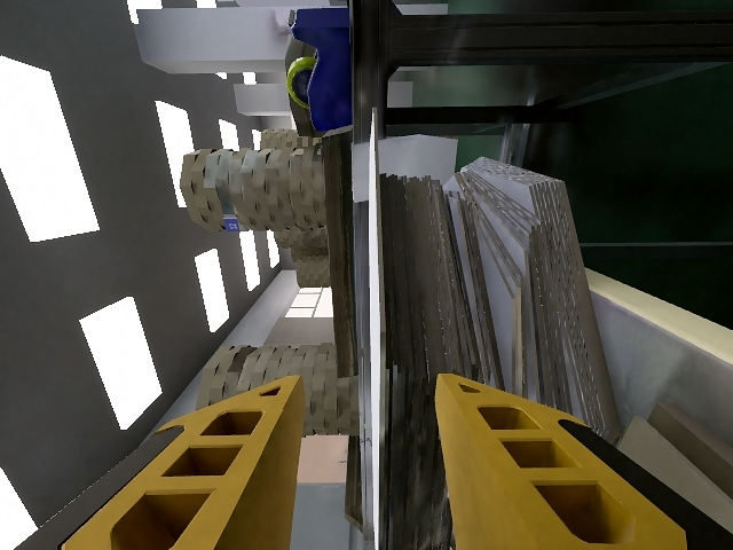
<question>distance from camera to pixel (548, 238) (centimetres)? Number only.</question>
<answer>17.7</answer>
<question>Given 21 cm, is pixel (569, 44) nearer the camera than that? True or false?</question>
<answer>False.</answer>
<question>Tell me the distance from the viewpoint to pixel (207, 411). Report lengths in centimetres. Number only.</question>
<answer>6.7</answer>
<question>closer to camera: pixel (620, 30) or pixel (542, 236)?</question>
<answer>pixel (542, 236)</answer>
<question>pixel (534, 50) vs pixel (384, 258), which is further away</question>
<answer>pixel (534, 50)</answer>
